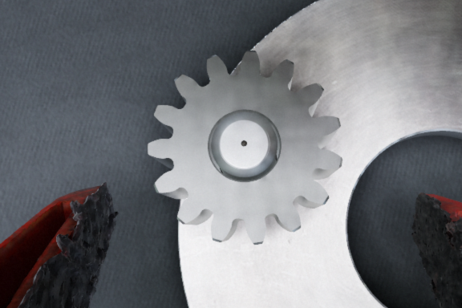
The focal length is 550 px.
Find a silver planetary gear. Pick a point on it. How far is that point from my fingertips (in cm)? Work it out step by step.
Where the fingertips would meet: at (267, 223), depth ~ 11.2 cm
Silver planetary gear: at (245, 204), depth ~ 11.6 cm
Forward = object depth - fingertip depth = 11.6 - 11.2 = 0.4 cm
Right of the fingertips ~ -0.5 cm
Down from the fingertips ~ -0.4 cm
Total distance = sqrt(forward**2 + right**2 + down**2) = sqrt(0.4**2 + (-0.5)**2 + (-0.4)**2) = 0.8 cm
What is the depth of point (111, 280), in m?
0.148
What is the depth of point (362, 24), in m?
0.146
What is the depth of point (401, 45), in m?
0.145
